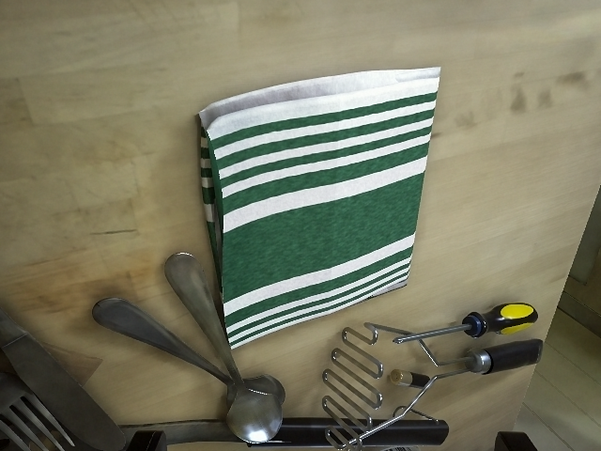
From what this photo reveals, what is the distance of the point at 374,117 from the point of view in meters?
0.284

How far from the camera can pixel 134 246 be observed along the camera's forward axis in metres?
0.267

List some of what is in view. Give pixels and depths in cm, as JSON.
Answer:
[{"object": "butter knife", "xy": [22, 357], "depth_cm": 26.1}, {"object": "black handled masher", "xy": [533, 349], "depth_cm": 52.1}, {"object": "spoon", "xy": [257, 411], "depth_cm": 34.5}, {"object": "brown paper", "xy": [67, 359], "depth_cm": 28.0}, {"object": "fork", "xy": [11, 386], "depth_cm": 26.8}, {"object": "green striped towel", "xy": [292, 243], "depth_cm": 30.0}]

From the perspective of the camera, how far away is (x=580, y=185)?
44.4 cm

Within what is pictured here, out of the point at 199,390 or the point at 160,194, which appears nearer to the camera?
the point at 160,194

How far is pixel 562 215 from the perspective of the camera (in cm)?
45.4

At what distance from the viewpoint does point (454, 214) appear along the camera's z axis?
0.381 meters

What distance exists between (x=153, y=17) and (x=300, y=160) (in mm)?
106

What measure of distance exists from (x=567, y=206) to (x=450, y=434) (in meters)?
0.318

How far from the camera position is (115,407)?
1.041 feet

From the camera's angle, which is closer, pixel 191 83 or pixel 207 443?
pixel 191 83

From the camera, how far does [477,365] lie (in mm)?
476

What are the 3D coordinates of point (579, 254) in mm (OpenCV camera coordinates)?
(577, 59, 954)

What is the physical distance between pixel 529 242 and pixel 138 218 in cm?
36.9

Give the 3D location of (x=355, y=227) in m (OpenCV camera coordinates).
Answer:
(0.038, 0.002, 0.320)

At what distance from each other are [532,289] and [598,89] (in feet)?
0.704

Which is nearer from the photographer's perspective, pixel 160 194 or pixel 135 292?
pixel 160 194

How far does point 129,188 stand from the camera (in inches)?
9.82
